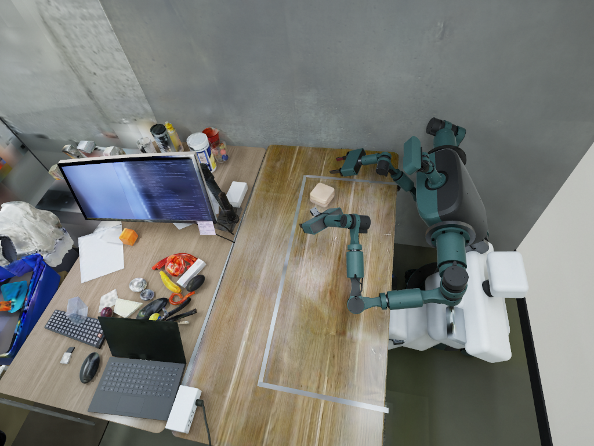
Q1. I need to know: is the white power strip at (177,424) nearer the camera than the clear box at (76,311) is?
A1. Yep

Q2. In terms of distance to the camera, which is greater: point (463,180) or the dark-lidded cylindrical container at (163,139)?
A2. dark-lidded cylindrical container at (163,139)

Q3. Does point (387,120) appear deeper in the image than the dark laptop at (162,382)?
A3. Yep

Q4. Find the distance between the black computer mouse at (87,369) and the camera. [meters] Roughly is fine. Leave out the unit.
A4. 1.4

